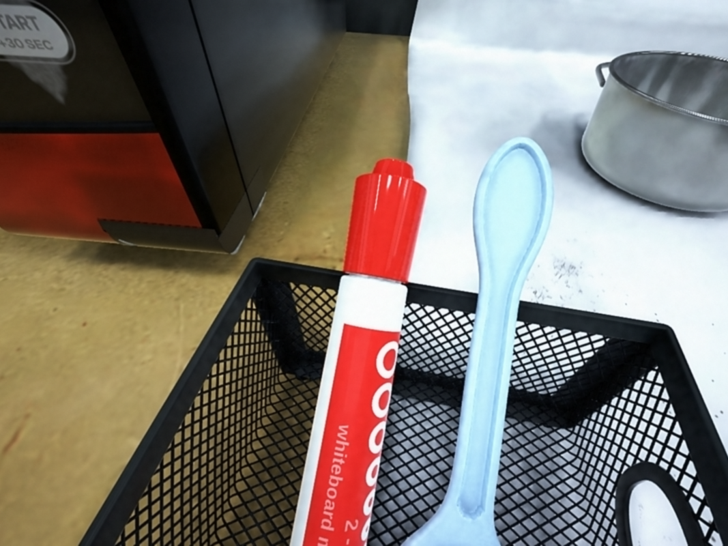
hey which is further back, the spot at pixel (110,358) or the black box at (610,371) The spot at pixel (110,358).
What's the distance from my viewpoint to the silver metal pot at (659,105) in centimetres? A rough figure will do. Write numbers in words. Nineteen centimetres.
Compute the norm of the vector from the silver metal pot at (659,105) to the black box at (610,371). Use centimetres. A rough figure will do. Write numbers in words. Seventeen centimetres.
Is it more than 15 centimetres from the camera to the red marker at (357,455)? No.
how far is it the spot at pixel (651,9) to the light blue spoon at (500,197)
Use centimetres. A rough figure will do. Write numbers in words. Forty-five centimetres.
